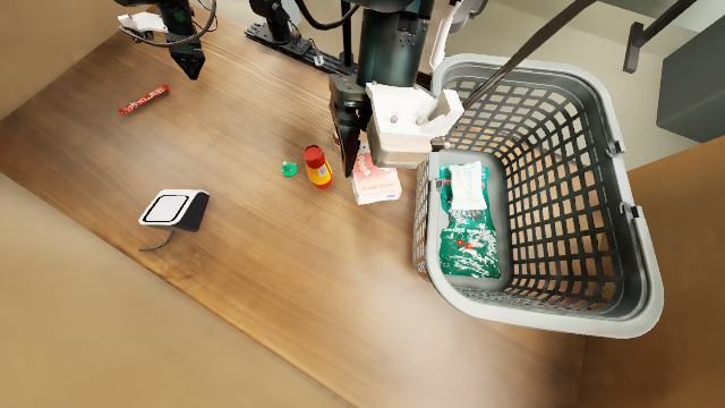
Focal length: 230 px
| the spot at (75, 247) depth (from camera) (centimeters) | 47 |
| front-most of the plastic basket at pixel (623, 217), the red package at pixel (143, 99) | plastic basket |
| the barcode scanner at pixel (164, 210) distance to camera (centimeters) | 54 |
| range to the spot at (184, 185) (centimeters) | 62 |
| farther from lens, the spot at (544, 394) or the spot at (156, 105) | spot at (156, 105) |
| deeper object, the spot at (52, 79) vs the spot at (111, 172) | spot at (52, 79) |
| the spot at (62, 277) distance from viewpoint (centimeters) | 36 |
